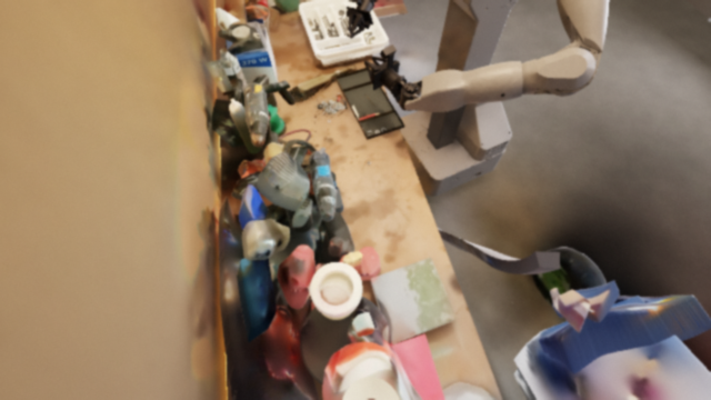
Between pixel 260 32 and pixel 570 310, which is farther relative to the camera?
pixel 260 32

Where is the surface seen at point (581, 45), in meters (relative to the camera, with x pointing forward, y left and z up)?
(0.856, -0.584, 0.400)

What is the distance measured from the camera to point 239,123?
3.484 ft

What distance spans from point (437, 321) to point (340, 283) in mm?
288

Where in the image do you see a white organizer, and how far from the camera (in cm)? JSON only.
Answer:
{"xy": [316, 8], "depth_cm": 156.7}

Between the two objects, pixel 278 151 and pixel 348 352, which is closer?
pixel 348 352

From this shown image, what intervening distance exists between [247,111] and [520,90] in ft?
2.55

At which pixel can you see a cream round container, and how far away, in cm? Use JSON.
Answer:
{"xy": [341, 291], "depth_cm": 75.8}

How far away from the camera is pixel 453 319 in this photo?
0.86 meters

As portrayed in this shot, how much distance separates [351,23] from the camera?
127.7cm

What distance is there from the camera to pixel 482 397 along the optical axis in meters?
0.79

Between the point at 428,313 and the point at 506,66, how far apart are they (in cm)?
70.5

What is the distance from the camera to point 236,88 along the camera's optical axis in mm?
1133

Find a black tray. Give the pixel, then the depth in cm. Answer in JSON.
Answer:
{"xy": [352, 85], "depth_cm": 135.2}

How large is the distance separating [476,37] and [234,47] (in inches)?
35.50

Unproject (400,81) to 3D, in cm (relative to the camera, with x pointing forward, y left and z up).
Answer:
(102.7, -13.9, 36.7)

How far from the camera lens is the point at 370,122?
1250 millimetres

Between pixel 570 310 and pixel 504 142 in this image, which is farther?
pixel 504 142

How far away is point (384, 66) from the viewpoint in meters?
1.08

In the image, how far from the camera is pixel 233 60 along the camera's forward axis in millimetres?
1148
